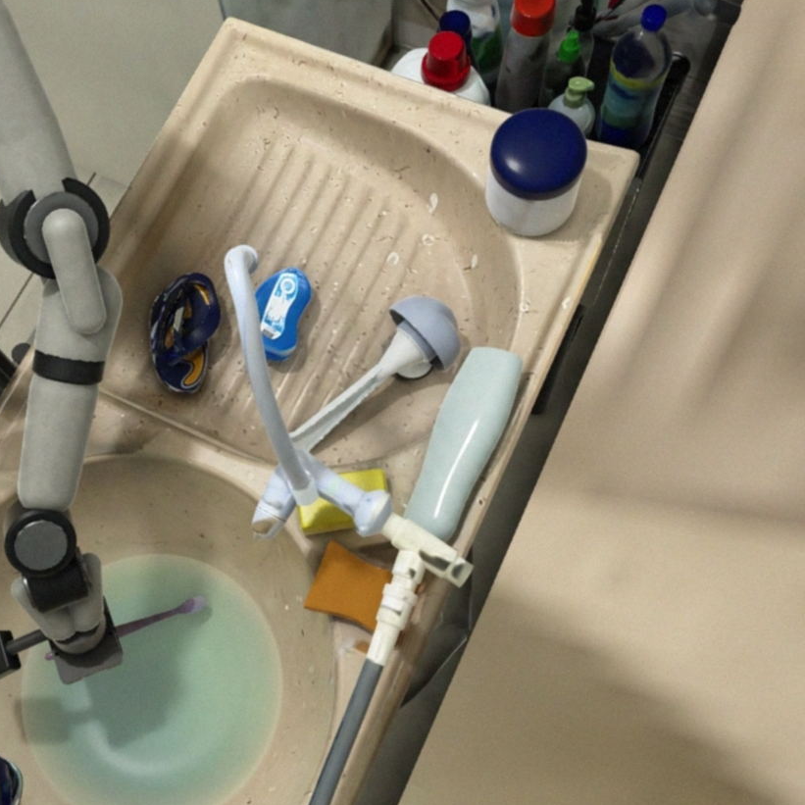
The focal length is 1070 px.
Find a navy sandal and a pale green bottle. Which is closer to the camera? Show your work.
Navy sandal: pixel (175, 334), depth ≈ 118.9 cm
Pale green bottle: pixel (480, 418), depth ≈ 103.9 cm
Compare the depths: 103.9 < 118.9
Closer to the camera: pale green bottle
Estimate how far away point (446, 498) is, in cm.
102.3
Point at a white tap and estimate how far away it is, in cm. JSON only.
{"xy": [449, 565], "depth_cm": 94.0}
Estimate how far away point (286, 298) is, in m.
1.22
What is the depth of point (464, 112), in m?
1.22
